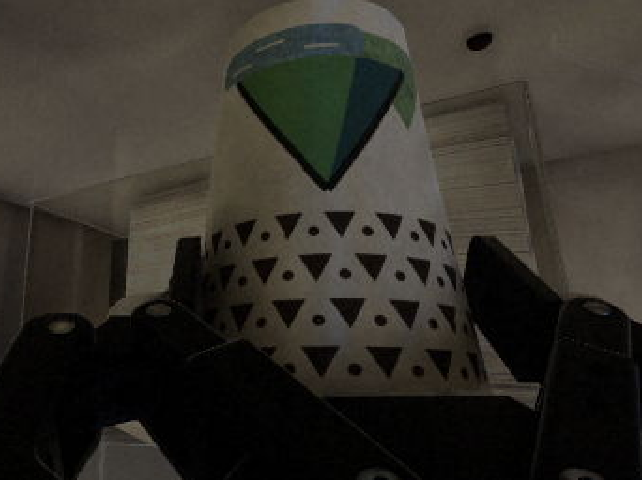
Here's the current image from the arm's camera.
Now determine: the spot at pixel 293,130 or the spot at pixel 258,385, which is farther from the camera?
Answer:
the spot at pixel 293,130
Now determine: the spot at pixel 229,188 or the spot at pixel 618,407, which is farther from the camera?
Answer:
the spot at pixel 229,188
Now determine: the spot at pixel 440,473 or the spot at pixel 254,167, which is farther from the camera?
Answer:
the spot at pixel 254,167
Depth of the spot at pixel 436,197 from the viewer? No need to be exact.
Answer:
6 inches
